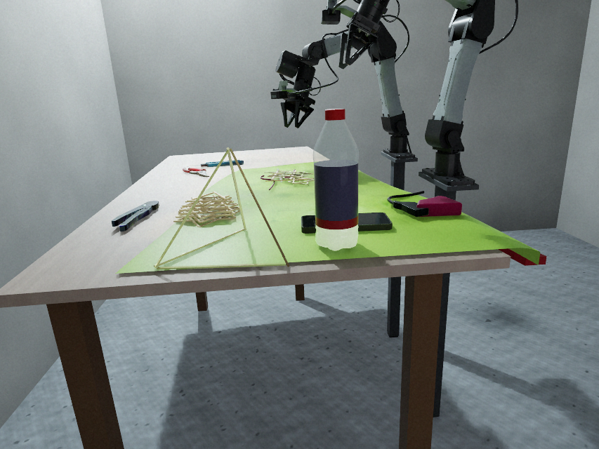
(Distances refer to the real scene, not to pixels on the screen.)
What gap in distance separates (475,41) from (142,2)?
2.151 m

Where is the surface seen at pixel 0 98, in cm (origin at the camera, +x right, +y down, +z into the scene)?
(-107.7, -45.4, 145.2)

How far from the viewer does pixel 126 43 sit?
2.462 m

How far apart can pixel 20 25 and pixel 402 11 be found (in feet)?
6.658

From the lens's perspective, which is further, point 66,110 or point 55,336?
point 66,110

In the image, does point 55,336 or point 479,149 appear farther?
point 479,149

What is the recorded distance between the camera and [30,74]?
164.4 centimetres

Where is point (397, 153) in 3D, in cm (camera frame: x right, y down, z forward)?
(35.9, -25.9, 149.5)

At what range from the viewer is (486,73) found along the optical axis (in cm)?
264.8

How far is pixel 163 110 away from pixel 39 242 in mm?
1261

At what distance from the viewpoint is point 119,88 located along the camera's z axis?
2535mm

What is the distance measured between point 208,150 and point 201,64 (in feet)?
1.737

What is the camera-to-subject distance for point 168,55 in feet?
8.189

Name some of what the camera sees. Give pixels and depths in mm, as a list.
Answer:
- clear plastic bottle (344, 177): 598 mm
- black smartphone (369, 225): 721 mm

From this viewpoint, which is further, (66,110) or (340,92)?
(340,92)

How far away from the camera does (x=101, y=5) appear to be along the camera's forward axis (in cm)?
239.3

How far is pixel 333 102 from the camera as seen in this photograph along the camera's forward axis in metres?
2.643

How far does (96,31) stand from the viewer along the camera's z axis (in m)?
2.302
